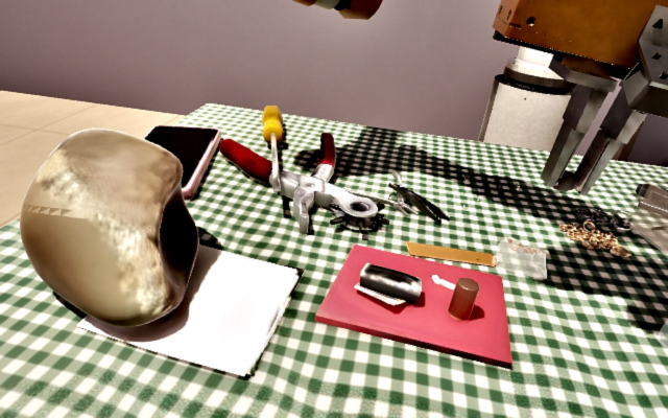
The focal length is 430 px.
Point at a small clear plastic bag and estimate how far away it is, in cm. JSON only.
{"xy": [527, 262], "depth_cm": 36.1}
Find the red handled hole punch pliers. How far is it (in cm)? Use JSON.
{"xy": [294, 186], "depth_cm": 42.0}
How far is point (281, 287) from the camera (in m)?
0.311
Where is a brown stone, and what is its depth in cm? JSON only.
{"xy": [77, 214], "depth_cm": 24.8}
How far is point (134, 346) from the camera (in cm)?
26.1
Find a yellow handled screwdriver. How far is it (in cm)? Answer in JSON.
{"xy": [268, 115], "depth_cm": 56.7}
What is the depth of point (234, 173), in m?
0.473
